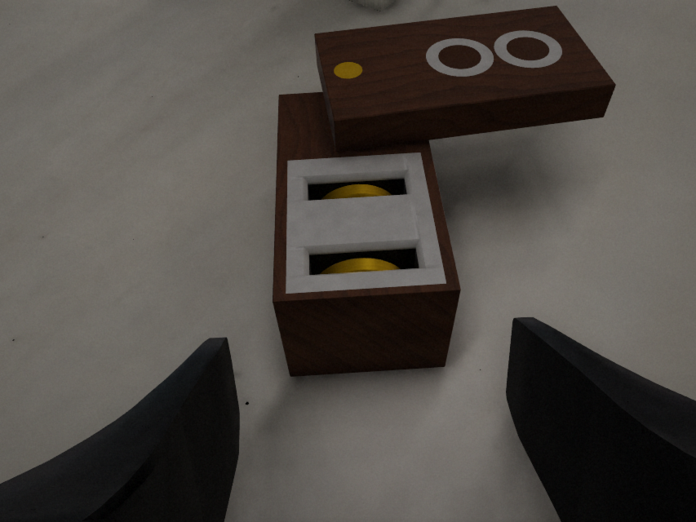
Q1. Relative to the camera, is the point at (x=90, y=67) farther off than the wooden box at (x=539, y=78)?
A: Yes
B: No
A1. A

Q2. How far is the point at (x=417, y=10) from me, looking through this camera?
A: 10.8 inches
B: 6.1 inches
A2. A

Q3. What is the depth value of the point at (x=433, y=234)?
A: 5.5 inches
B: 2.0 inches
C: 1.2 inches
D: 3.3 inches
A3. A

Q4. Which is the more distant of the point at (x=71, y=469) and the point at (x=658, y=341)?
A: the point at (x=71, y=469)
B: the point at (x=658, y=341)
A4. B

Q5. Tell me how far into the scene the point at (x=588, y=267) sits, measured from the camera.
A: 7.0 inches
B: 1.6 inches
C: 3.3 inches
D: 0.7 inches
A5. A

Q6. What depth would a depth sensor at the camera report for the point at (x=621, y=186)?
A: 7.8 inches
B: 13.3 inches
A6. A

